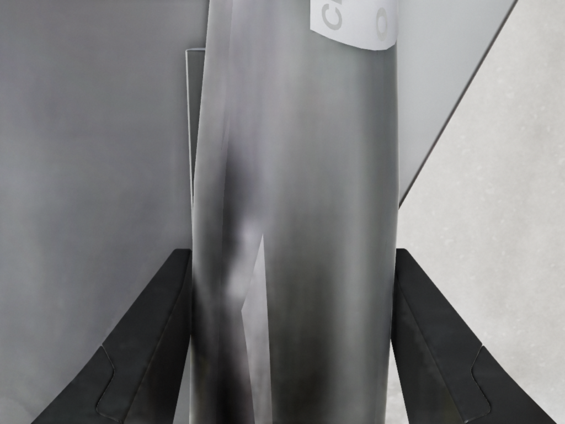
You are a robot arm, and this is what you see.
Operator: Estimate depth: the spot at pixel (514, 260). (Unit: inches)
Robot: 40.0
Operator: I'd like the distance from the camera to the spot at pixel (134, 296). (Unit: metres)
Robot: 0.180
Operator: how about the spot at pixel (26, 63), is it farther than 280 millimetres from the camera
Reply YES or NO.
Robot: NO
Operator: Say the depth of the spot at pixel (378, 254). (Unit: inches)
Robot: 4.9
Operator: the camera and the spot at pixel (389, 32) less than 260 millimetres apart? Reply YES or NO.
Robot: YES
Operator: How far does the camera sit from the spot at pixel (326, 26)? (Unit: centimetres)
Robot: 10.6
